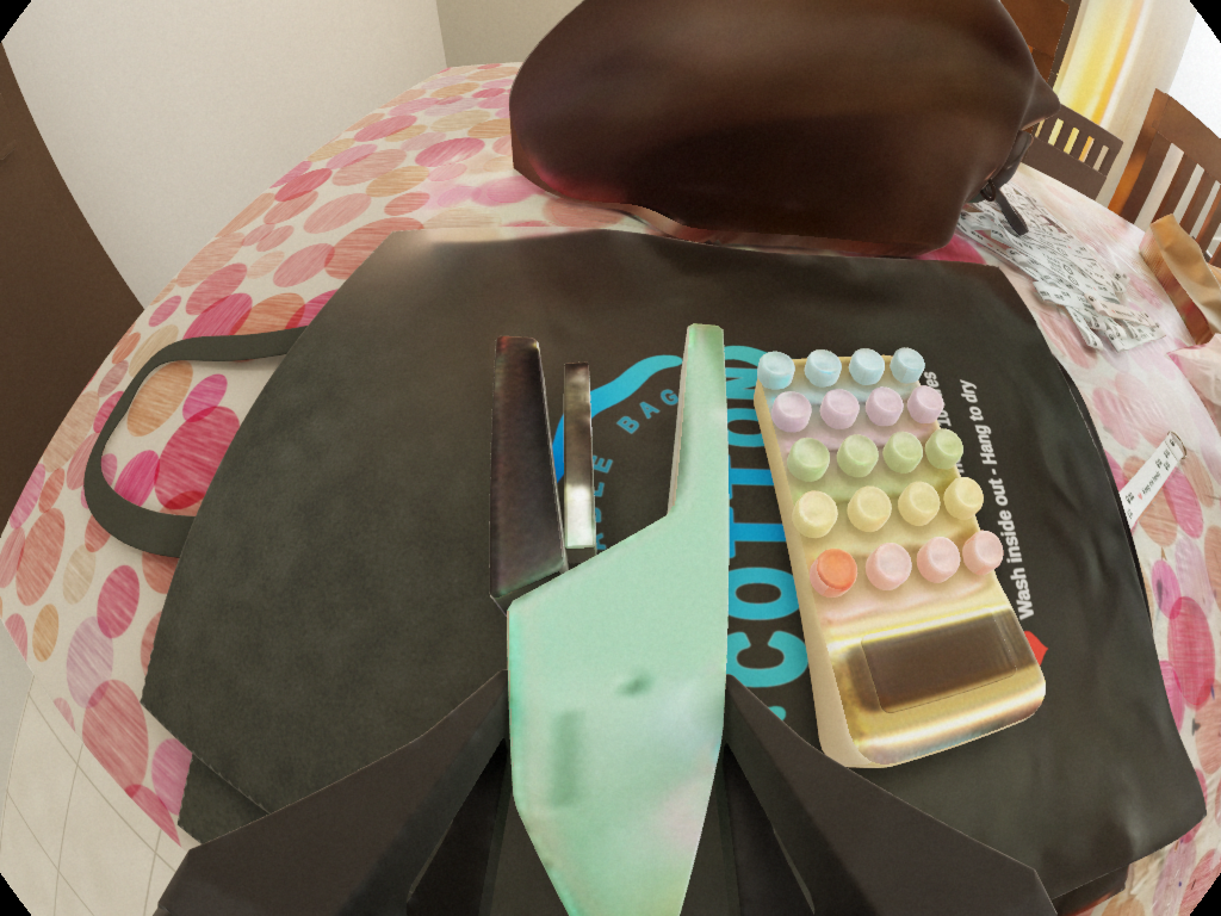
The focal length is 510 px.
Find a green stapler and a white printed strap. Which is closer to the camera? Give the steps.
Green stapler: at (630, 699), depth ≈ 8.8 cm
White printed strap: at (1150, 487), depth ≈ 18.6 cm
Compare the depths: 8.8 < 18.6
Answer: green stapler
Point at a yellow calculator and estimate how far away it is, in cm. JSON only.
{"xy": [884, 639], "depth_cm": 12.2}
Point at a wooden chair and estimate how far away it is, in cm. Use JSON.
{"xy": [1126, 200], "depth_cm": 43.4}
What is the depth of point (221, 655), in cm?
14.0
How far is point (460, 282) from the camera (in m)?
0.240
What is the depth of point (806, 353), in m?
0.204
